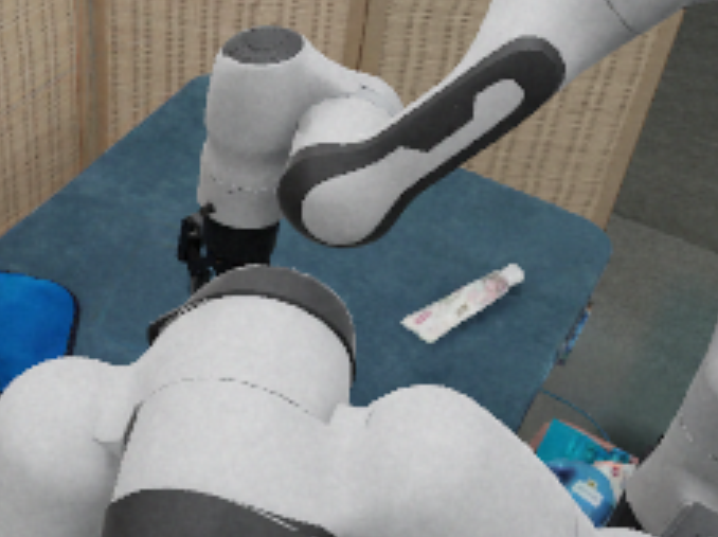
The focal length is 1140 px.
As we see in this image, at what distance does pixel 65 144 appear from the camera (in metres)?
2.117

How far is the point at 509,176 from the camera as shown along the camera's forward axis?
2.297 m

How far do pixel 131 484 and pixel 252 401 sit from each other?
0.070 metres

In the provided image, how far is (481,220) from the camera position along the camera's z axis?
64.89 inches

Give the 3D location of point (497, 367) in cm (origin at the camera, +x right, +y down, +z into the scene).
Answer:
(17.0, 12.2, 143.0)

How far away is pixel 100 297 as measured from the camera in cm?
142.0

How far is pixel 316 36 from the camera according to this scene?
6.734ft

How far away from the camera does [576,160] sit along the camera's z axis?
2277 millimetres

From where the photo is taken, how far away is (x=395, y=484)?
553 millimetres

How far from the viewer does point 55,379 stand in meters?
0.612

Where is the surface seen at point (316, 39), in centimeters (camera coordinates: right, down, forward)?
(-7.8, -41.4, 205.7)

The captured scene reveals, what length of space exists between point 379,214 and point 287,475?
1.359 ft

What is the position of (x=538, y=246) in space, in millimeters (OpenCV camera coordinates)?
(252, -32, 1623)

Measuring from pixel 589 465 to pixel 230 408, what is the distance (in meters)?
1.554

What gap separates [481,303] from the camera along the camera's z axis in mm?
1489

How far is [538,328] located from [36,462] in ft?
3.248
